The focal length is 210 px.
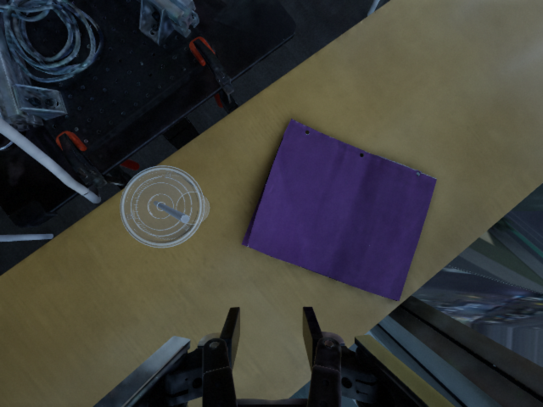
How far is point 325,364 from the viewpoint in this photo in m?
0.10

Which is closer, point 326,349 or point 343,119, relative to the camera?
point 326,349

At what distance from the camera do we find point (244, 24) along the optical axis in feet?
1.29

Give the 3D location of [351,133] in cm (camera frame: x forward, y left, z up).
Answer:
(39.7, -14.9, 13.0)

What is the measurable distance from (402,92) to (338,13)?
1147 millimetres

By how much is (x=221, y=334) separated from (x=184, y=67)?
1.358 ft

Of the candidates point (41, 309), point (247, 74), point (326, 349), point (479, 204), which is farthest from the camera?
point (247, 74)

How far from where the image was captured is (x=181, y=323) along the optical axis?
36.6cm

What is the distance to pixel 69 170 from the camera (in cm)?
36.5

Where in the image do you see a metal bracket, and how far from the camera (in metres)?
(41, 98), 0.348 metres

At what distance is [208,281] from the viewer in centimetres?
37.1

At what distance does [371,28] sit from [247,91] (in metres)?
0.83

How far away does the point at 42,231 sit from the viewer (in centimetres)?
104.7

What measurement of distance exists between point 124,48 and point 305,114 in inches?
13.05

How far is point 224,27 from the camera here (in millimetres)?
390

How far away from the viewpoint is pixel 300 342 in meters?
0.38

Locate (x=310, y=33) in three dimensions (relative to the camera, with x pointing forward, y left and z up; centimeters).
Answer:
(116.7, -21.1, 92.8)

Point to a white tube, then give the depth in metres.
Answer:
(37, 155), 0.319 metres

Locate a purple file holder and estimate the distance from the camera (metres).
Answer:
[329,203], 0.379 metres

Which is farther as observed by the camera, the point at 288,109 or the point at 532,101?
the point at 532,101

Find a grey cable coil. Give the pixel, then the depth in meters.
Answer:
(14, 8), 0.326 meters
